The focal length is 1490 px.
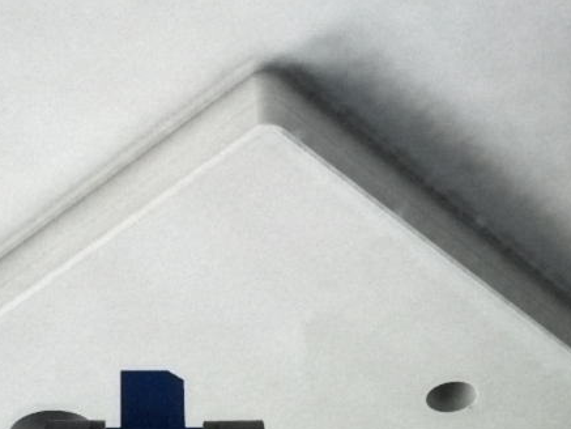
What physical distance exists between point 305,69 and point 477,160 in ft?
0.118

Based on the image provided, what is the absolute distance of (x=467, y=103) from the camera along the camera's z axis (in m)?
0.239

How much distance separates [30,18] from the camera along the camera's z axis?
219 millimetres

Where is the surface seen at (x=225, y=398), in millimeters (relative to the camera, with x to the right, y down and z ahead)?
(-11, 33, 268)

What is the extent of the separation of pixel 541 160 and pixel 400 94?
0.096 feet

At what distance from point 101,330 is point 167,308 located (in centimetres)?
1.3

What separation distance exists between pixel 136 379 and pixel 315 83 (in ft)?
0.220

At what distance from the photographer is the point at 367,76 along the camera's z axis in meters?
0.233

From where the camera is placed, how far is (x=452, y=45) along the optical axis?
0.230 metres

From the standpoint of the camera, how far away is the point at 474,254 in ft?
0.830

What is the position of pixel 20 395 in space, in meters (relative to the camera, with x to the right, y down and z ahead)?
(-0.047, 0.032, 0.263)

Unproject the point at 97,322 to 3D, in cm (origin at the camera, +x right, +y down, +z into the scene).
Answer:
(-3.2, 1.8, 25.0)

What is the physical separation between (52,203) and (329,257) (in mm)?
47

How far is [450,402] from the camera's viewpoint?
27.8 cm

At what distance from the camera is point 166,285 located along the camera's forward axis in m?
0.244

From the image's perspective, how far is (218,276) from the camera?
9.60 inches

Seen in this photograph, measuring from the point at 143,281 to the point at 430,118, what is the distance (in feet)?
0.175

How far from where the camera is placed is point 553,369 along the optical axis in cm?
26.9
